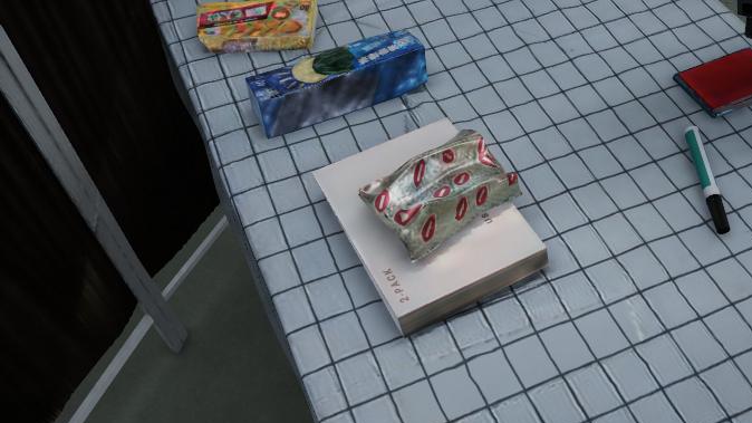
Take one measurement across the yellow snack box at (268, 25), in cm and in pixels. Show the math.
Real size ≈ 15.4 cm
Endpoints: (197, 28), (315, 24)
Size in pixels = sqrt((315 - 197)^2 + (28 - 24)^2) = 118 px
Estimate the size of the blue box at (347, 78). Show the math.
Real size ≈ 21.4 cm
Endpoints: (252, 110), (424, 53)
Size in pixels = sqrt((424 - 252)^2 + (110 - 53)^2) = 181 px
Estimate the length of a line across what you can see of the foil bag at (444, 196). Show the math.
Real size ≈ 8.6 cm
Endpoints: (418, 154), (463, 226)
Size in pixels = sqrt((463 - 418)^2 + (226 - 154)^2) = 85 px
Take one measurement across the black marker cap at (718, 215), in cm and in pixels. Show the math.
Real size ≈ 4.6 cm
Endpoints: (711, 194), (725, 234)
Size in pixels = sqrt((725 - 711)^2 + (234 - 194)^2) = 42 px
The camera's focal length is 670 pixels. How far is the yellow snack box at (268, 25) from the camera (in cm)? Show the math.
Distance = focal length * real size / size in pixels = 670 * 15.4 / 118 = 87.4 cm
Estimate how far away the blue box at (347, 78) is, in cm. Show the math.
Distance = focal length * real size / size in pixels = 670 * 21.4 / 181 = 79.2 cm
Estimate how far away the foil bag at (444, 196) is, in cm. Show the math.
Distance = focal length * real size / size in pixels = 670 * 8.6 / 85 = 67.8 cm
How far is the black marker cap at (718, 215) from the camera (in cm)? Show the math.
Distance = focal length * real size / size in pixels = 670 * 4.6 / 42 = 73.4 cm
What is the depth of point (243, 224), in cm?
72.6
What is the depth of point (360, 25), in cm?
90.6
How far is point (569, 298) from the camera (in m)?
0.670
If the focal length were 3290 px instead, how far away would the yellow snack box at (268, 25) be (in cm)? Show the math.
Distance = focal length * real size / size in pixels = 3290 * 15.4 / 118 = 429.4 cm
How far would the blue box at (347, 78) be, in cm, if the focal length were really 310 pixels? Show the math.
Distance = focal length * real size / size in pixels = 310 * 21.4 / 181 = 36.7 cm
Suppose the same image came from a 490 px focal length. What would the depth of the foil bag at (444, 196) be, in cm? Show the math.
Distance = focal length * real size / size in pixels = 490 * 8.6 / 85 = 49.6 cm
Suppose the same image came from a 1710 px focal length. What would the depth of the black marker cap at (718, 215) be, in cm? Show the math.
Distance = focal length * real size / size in pixels = 1710 * 4.6 / 42 = 187.3 cm
